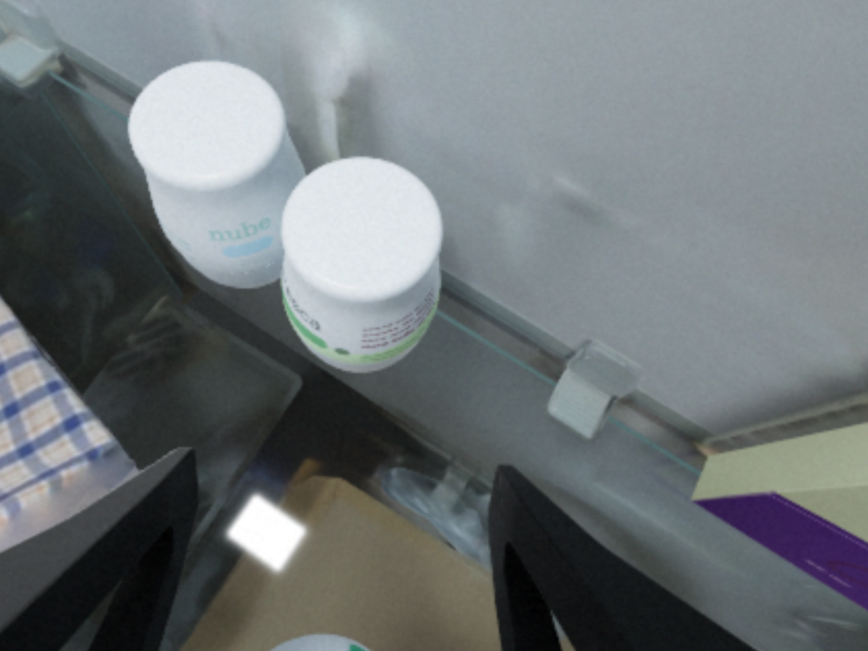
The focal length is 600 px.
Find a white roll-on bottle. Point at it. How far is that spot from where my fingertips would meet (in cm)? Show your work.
Where the fingertips would meet: at (346, 480), depth ≈ 12.0 cm
White roll-on bottle: at (332, 297), depth ≈ 16.4 cm
Forward = object depth - fingertip depth = 16.4 - 12.0 = 4.4 cm
Right of the fingertips ≈ -0.8 cm
Down from the fingertips ≈ -3.8 cm
Straight-line distance = √(forward² + right² + down²) = √(4.4² + (-0.8)² + (-3.8)²) = 5.9 cm
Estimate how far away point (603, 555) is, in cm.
8.2
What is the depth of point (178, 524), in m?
0.108
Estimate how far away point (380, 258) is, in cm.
16.5
